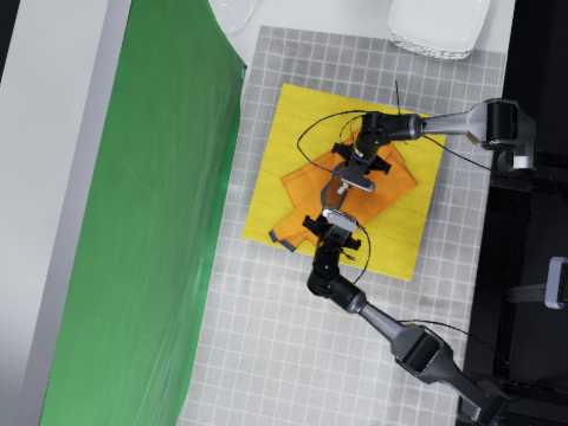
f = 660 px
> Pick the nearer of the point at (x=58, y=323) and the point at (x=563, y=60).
The point at (x=58, y=323) is closest.
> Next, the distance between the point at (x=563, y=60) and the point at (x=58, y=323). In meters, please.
2.23 meters
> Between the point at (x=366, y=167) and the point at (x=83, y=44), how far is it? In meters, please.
My estimate is 0.93 meters.
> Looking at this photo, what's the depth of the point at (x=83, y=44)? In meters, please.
Its depth is about 1.87 meters.
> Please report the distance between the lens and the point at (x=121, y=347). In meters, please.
1.16 meters.
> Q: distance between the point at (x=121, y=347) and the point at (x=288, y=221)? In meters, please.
I get 0.62 meters.
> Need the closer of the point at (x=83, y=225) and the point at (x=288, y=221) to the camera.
The point at (x=83, y=225) is the nearer one.
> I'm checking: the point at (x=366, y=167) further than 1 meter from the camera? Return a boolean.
true
